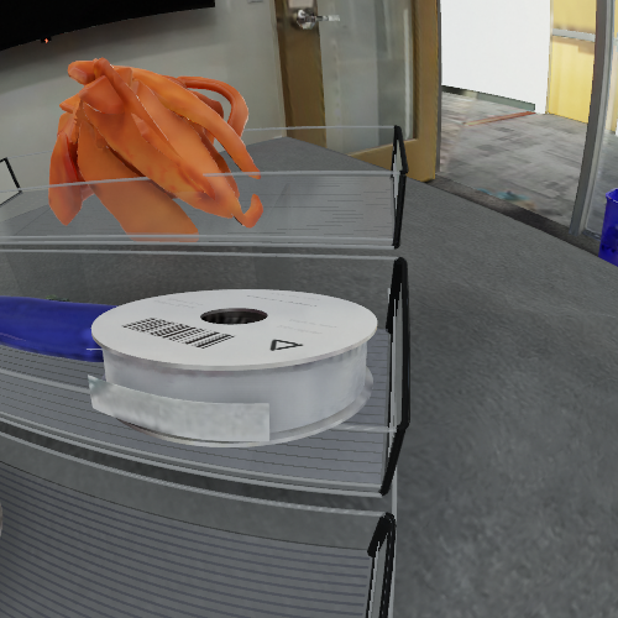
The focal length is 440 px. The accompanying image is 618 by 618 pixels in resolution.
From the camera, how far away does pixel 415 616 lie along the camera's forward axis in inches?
4.54

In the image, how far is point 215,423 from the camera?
8.9cm

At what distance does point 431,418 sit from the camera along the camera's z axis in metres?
0.183

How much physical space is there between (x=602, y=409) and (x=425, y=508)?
10.1 cm

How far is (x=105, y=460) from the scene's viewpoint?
0.170 meters

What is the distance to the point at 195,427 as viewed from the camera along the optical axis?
90mm

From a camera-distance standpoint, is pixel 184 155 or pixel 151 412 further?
pixel 184 155

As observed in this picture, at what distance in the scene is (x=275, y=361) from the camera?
0.090m

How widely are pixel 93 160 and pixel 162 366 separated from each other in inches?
4.46

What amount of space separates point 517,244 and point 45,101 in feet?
5.234

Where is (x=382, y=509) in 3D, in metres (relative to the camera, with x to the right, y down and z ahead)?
(0.027, 0.075, 0.150)

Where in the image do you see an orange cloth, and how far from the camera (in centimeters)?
(124, 126), 13.6 centimeters

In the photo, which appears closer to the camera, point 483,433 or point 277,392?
point 277,392

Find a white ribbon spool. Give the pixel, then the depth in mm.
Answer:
[199,350], 95 mm

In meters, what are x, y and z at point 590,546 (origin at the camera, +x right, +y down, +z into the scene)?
(0.104, 0.090, 0.123)

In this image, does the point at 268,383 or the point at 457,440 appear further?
the point at 457,440

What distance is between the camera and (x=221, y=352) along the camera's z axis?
94 mm

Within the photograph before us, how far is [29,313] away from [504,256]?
0.951ft

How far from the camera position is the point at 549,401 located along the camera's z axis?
18.3cm
